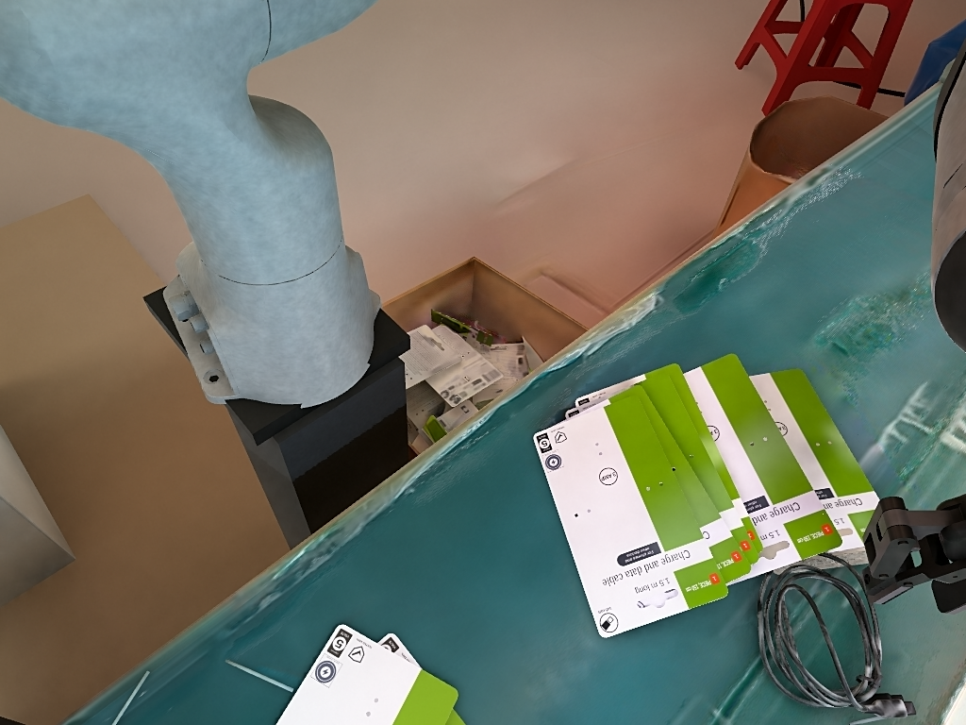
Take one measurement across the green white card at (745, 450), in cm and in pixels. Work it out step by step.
Physical size ≈ 17.9 cm
Opposite edges: (714, 360), (785, 565)
Size in pixels = √((785 − 714)² + (565 − 360)²) = 217 px
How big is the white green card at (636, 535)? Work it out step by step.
Physical size ≈ 17.8 cm
Opposite edges: (593, 410), (665, 617)
Size in pixels = √((665 − 593)² + (617 − 410)²) = 219 px
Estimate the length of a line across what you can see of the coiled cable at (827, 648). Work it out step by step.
Physical size ≈ 8.6 cm
Opposite edges: (767, 673), (878, 628)
Size in pixels = √((878 − 767)² + (673 − 628)²) = 120 px
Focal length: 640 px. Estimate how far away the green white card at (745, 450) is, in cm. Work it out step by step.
Depth = focal length × physical size / size in pixels = 640 × 17.9 / 217 = 52.8 cm
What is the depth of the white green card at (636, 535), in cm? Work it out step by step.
Depth = focal length × physical size / size in pixels = 640 × 17.8 / 219 = 52.0 cm
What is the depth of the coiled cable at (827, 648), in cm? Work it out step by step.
Depth = focal length × physical size / size in pixels = 640 × 8.6 / 120 = 45.9 cm
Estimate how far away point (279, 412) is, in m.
0.561
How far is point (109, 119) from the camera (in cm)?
31.9
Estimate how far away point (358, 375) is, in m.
0.590
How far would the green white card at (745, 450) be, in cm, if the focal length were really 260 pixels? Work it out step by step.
Depth = focal length × physical size / size in pixels = 260 × 17.9 / 217 = 21.4 cm
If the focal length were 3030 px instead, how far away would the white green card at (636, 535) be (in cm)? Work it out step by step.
Depth = focal length × physical size / size in pixels = 3030 × 17.8 / 219 = 246.3 cm
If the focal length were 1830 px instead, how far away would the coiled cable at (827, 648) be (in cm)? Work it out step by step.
Depth = focal length × physical size / size in pixels = 1830 × 8.6 / 120 = 131.2 cm
